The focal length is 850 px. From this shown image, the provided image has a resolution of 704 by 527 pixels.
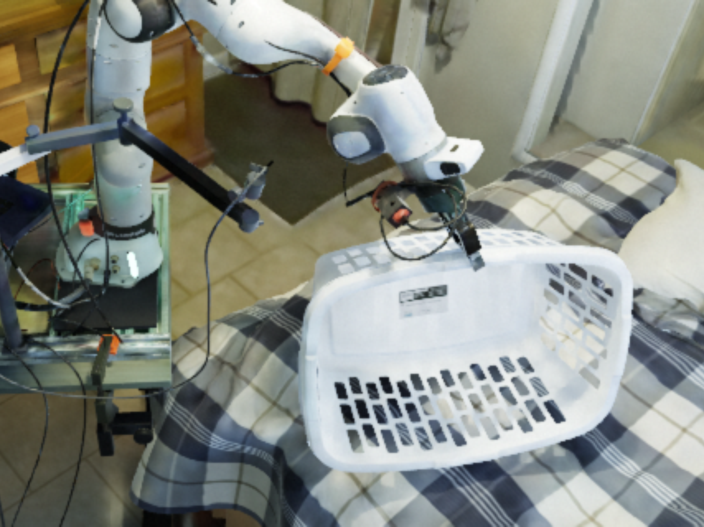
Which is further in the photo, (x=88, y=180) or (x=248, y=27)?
(x=88, y=180)

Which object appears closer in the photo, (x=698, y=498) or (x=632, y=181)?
(x=698, y=498)

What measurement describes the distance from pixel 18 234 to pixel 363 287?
713 millimetres

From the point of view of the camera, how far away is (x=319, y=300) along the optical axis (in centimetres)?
136.8

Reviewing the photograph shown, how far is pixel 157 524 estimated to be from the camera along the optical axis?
6.981 ft

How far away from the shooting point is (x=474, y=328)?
5.779 feet

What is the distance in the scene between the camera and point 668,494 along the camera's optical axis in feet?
5.465

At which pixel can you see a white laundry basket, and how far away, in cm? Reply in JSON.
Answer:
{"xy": [399, 330], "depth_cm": 172.3}

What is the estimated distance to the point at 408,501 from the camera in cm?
159.4

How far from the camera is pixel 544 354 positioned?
1755 mm

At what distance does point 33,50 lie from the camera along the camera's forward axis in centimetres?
243.7

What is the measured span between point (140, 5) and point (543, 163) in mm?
1414

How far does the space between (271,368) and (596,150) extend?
1207 mm

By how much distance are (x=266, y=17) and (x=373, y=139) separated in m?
0.246

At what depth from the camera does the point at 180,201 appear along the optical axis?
3.131m

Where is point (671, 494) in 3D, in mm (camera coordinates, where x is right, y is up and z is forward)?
(619, -449, 1666)

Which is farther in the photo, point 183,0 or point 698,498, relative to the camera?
point 698,498

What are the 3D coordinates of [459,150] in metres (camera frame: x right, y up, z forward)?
(0.160, 0.169, 1.281)
